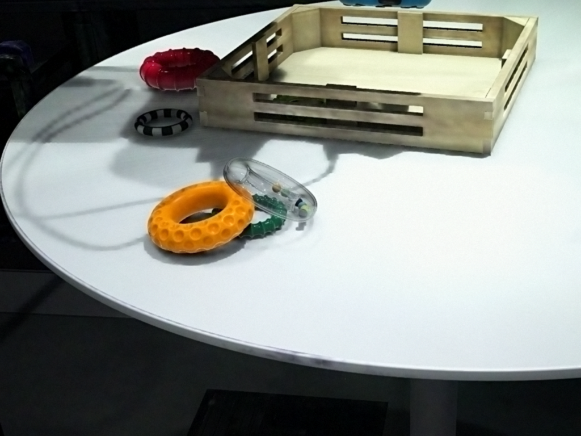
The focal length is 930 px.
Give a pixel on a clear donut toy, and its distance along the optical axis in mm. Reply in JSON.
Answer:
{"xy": [247, 176], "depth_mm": 728}

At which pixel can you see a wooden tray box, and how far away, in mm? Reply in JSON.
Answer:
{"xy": [459, 113], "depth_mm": 857}

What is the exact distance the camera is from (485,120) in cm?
85.1

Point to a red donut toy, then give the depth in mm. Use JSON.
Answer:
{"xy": [176, 75], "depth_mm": 1054}

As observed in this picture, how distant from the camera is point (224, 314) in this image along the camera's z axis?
2.151 ft

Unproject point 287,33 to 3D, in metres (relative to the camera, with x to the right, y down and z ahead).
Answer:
(-0.004, -0.226, 1.137)

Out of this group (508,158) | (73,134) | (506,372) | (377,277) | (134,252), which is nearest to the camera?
(506,372)

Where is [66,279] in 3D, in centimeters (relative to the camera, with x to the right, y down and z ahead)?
(-17.4, 4.7, 72.0)

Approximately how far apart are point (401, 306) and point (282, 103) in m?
0.33

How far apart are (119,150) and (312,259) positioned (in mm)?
300

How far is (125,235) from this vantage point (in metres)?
0.77

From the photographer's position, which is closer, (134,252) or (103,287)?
(103,287)

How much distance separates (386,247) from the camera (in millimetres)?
725

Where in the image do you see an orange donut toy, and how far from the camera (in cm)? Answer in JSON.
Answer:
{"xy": [226, 223], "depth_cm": 71.8}

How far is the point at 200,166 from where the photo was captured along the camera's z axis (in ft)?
2.89

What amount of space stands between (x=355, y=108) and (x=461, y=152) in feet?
0.36

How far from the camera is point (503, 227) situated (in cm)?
74.3

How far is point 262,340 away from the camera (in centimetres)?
62.4

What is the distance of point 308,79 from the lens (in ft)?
3.52

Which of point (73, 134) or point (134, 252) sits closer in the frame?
point (134, 252)

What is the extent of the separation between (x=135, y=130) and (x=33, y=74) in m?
0.34
